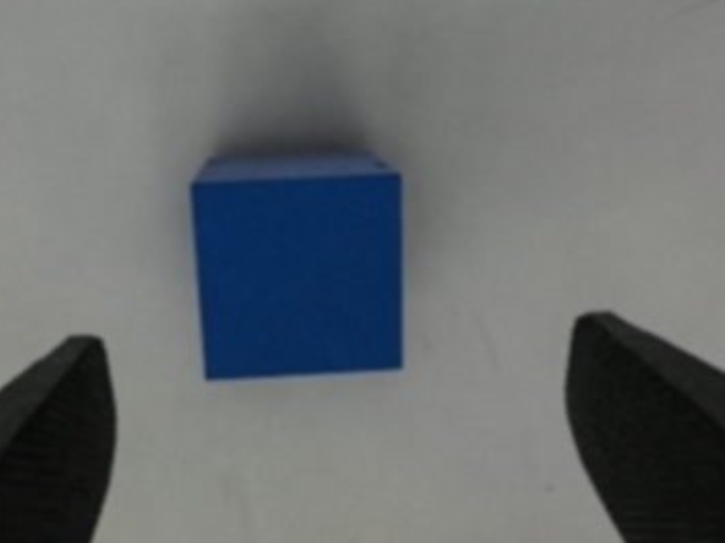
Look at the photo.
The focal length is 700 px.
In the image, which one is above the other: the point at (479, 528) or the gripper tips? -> The gripper tips.
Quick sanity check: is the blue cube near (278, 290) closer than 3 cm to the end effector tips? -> No.
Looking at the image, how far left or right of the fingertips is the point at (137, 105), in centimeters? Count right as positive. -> -5
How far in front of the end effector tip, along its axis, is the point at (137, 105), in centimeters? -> 11
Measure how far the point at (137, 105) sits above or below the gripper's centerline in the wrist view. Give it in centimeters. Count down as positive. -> -2
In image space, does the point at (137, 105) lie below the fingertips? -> No.
